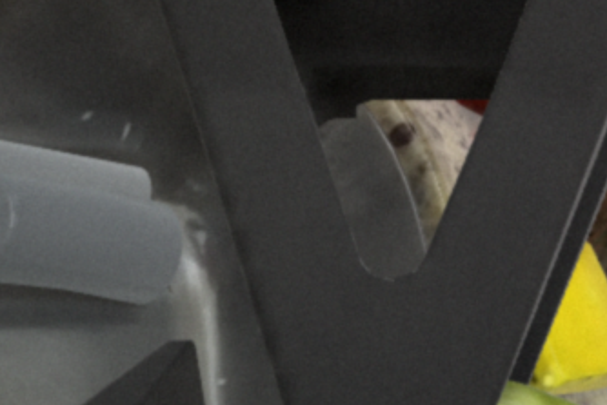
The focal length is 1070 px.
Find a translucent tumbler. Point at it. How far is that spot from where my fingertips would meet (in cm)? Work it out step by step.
Where the fingertips would meet: pixel (477, 387), depth ≈ 11.7 cm
Translucent tumbler: pixel (39, 231), depth ≈ 51.6 cm
Forward = object depth − fingertip depth = 51.6 − 11.7 = 39.9 cm
Right of the fingertips ≈ -18.9 cm
Down from the fingertips ≈ 1.9 cm
Total distance = √(forward² + right² + down²) = √(39.9² + (-18.9)² + 1.9²) = 44.2 cm
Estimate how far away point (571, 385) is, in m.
0.535
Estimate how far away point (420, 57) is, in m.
0.148
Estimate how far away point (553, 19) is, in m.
0.093
